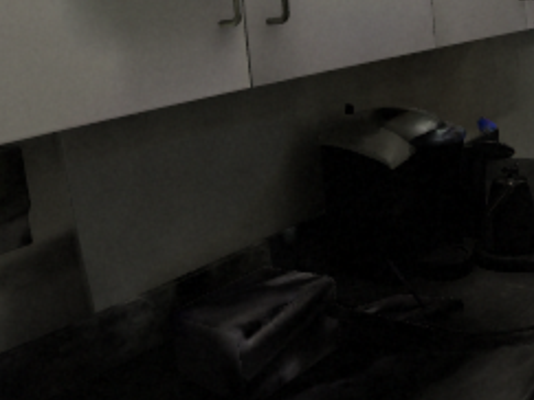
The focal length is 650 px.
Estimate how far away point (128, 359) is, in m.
0.989
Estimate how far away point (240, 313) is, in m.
0.881
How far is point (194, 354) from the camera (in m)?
0.888
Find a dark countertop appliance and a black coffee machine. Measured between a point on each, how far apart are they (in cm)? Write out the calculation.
Dark countertop appliance: pixel (214, 332), depth: about 84.5 cm
Black coffee machine: pixel (392, 185), depth: about 118.7 cm
Difference in the image plane: about 31.6 cm
Depth difference = 118.7 - 84.5 = 34.2 cm
Total distance = sqrt(difference in the image plane^2 + depth difference^2) = sqrt(31.6^2 + 34.2^2) = 46.6 cm
